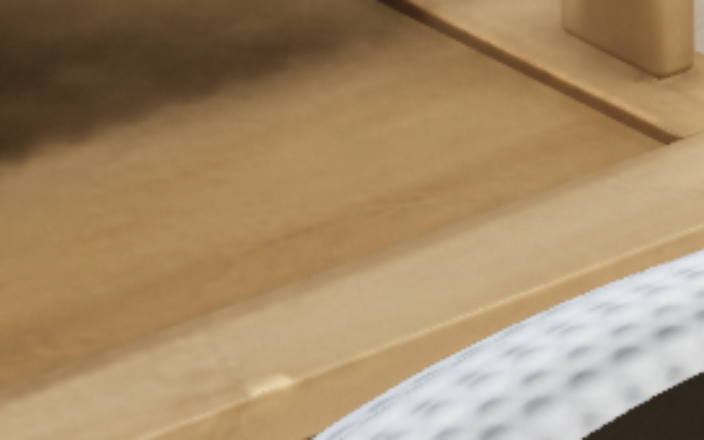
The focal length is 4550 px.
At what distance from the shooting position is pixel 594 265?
57.8 cm

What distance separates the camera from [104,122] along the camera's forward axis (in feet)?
2.068

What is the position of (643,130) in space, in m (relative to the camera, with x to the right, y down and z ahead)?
(0.040, -0.012, 0.619)

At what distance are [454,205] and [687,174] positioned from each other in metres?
0.031

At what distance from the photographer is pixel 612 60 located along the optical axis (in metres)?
0.635

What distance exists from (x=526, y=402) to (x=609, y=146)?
24.0cm

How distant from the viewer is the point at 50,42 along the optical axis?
0.656 m

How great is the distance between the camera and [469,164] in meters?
0.613

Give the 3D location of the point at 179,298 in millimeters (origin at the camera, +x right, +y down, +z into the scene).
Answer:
(-22, 10, 580)

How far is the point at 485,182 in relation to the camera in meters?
0.607

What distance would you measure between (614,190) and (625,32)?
40 mm

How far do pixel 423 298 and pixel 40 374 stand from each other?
49 mm

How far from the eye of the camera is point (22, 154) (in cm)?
62.2

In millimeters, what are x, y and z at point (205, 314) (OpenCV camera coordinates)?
(-18, 12, 576)

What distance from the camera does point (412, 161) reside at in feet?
2.015

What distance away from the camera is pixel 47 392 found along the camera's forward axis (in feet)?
1.817
